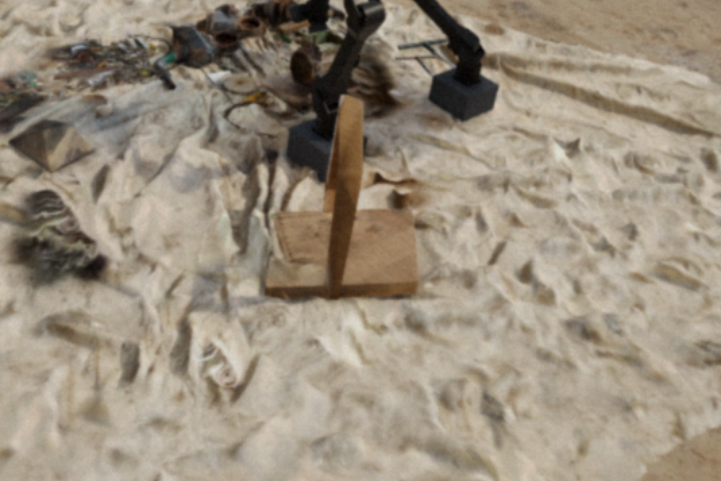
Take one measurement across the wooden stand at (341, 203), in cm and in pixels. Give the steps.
Physical span: about 42.7 cm
Opposite edges: (341, 96), (341, 298)
Apparent span = 298 - 96 = 202 px
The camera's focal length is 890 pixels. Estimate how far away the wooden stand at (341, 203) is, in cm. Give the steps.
Distance = focal length * physical span / apparent span = 890 * 42.7 / 202 = 188.1 cm
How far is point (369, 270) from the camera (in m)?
1.924
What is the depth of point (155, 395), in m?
1.587
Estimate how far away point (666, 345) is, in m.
1.947
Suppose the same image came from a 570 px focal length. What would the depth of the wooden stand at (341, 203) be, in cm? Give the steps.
Distance = focal length * physical span / apparent span = 570 * 42.7 / 202 = 120.5 cm
